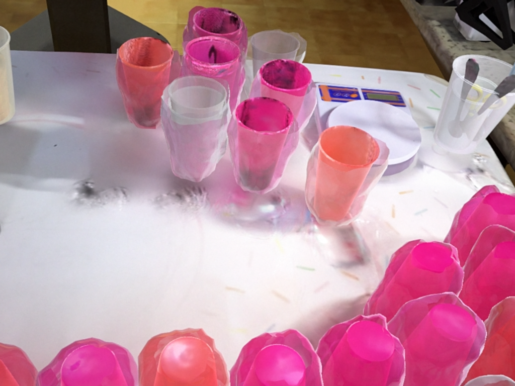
Actual length of the orange wrapped cup near x=349, y=162, please. (in m) No need to be exact.
0.13 m
Actual length of the pink cup near x=266, y=126, please. (in m) No need to be exact.
0.13 m
Width across the orange wrapped cup near x=349, y=162, please. (in m) No need to be exact.
0.09 m
How about the pink cup near x=266, y=126, does it exceed 0.05 m across?
yes
